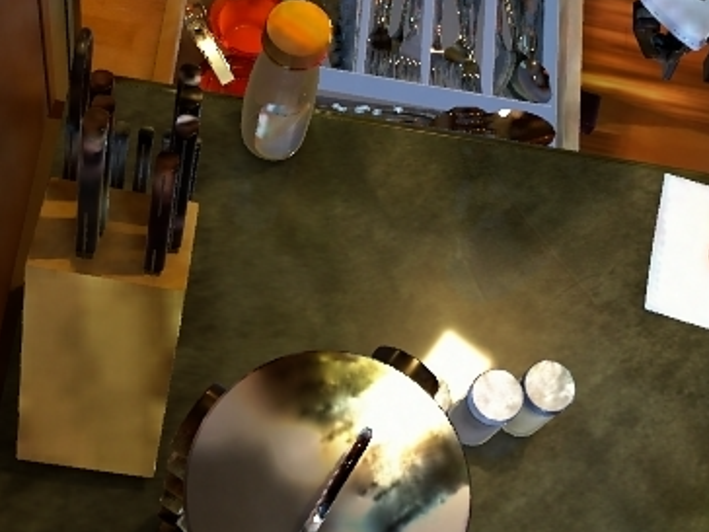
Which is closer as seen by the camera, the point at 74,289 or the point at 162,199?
the point at 162,199

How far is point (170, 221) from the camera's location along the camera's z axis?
82.8 cm

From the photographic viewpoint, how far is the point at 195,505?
0.703m

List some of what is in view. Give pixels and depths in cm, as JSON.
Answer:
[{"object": "wooden knife block", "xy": [90, 318], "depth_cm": 88.4}, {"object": "round silver container", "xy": [308, 437], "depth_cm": 72.2}]

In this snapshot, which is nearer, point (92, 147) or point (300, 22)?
point (92, 147)

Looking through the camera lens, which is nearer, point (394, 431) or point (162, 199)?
point (394, 431)

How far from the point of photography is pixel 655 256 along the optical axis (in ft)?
3.873

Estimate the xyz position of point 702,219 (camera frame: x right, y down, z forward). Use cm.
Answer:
(33.5, -4.5, 120.5)

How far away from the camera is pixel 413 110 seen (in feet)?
4.427

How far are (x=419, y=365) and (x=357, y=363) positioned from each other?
0.139 ft

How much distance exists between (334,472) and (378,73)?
70.8cm

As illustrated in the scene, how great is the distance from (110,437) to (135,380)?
0.073m

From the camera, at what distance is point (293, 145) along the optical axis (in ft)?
3.683

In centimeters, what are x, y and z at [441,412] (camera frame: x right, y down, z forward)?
(5.1, 8.6, 74.6)

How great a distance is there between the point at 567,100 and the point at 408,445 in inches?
27.16

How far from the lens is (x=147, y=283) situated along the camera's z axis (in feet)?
2.820

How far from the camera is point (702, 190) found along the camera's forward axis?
3.989 ft

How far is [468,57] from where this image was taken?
1.391 meters
